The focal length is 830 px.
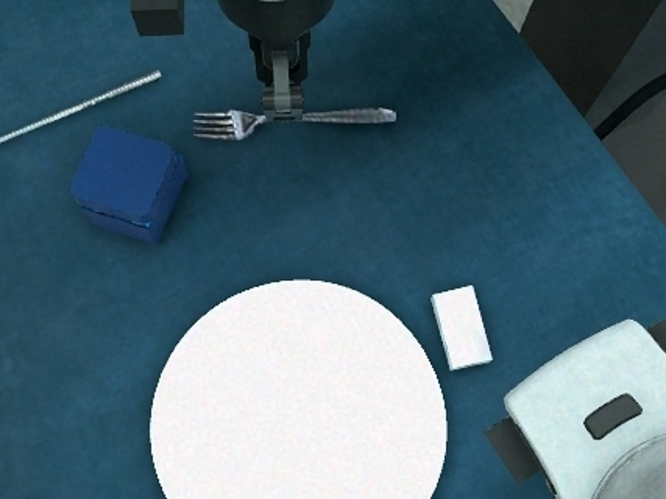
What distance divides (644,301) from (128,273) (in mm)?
396

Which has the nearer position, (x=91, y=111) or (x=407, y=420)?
(x=407, y=420)

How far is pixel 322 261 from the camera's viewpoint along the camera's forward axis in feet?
2.093

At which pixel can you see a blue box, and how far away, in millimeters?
(134, 181), 600 millimeters

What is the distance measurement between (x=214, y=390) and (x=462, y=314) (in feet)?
0.628

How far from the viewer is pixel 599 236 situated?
64.9 cm

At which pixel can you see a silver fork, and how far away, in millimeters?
[353, 114], 670 millimeters

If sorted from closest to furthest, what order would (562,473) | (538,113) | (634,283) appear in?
(562,473)
(634,283)
(538,113)

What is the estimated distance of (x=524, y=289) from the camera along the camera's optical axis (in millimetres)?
634

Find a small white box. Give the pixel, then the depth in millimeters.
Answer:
[446, 304], 618 millimeters

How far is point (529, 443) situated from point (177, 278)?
0.367m

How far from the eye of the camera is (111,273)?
0.632 metres

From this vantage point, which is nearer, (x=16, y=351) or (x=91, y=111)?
(x=16, y=351)

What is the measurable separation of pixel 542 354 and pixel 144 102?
375mm

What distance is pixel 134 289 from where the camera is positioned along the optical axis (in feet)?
2.061

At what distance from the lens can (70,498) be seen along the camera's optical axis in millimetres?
580

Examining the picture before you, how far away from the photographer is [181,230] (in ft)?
2.112

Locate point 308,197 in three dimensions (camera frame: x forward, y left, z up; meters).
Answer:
(0.654, 0.020, 0.041)

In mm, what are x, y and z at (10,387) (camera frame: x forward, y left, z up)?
(603, 237, -101)

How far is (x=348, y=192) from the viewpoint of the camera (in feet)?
2.153
